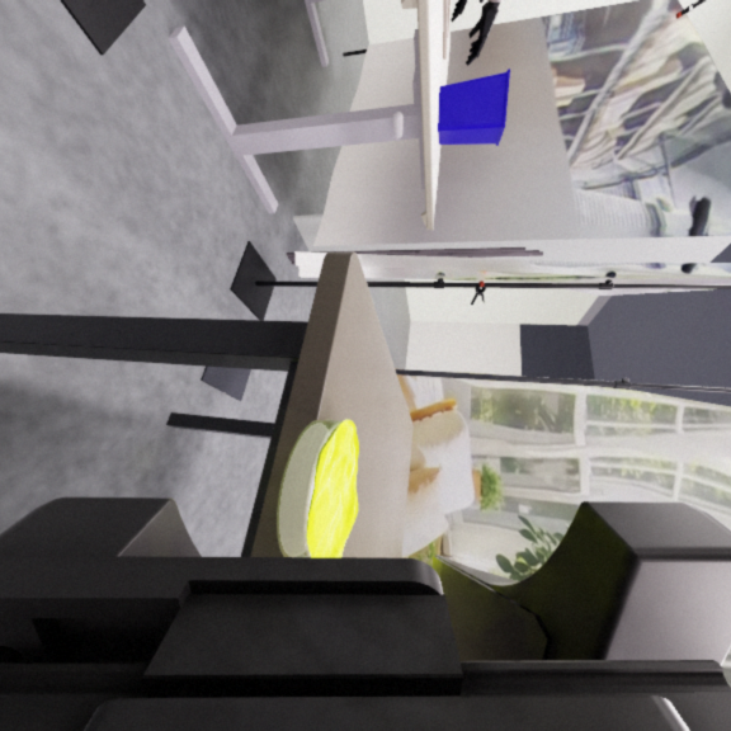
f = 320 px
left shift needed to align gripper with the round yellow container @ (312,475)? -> Yes.
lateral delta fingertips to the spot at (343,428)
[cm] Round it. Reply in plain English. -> Close to 2 cm to the left.
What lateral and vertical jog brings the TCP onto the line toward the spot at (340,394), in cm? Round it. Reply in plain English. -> Just 2 cm to the left and 3 cm up.
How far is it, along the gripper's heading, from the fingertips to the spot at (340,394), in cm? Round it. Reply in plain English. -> The spot at (340,394): 13 cm.
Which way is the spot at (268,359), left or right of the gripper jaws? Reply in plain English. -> Left!
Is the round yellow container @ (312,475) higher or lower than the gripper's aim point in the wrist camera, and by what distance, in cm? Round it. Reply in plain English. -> Roughly 2 cm up.
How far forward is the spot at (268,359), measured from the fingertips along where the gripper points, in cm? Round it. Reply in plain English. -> 19 cm.
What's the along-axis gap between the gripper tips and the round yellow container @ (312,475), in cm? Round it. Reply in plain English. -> 4 cm ahead.
